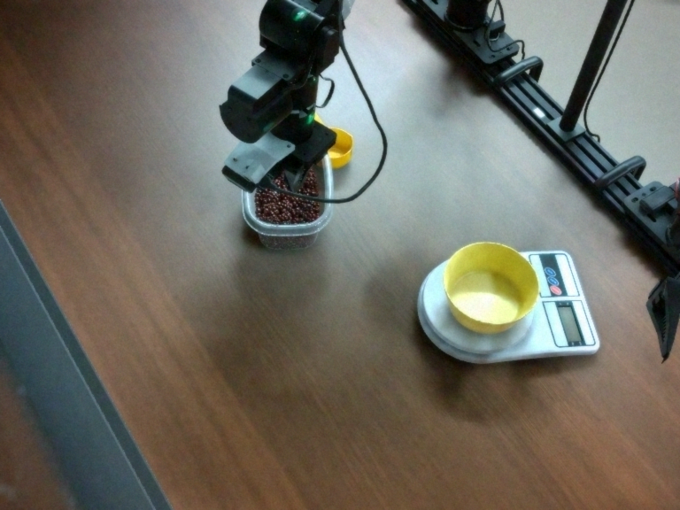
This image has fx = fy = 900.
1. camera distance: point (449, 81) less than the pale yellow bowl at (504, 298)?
no
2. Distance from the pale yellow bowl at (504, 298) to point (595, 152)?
~0.31 m
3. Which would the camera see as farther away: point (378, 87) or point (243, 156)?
point (378, 87)
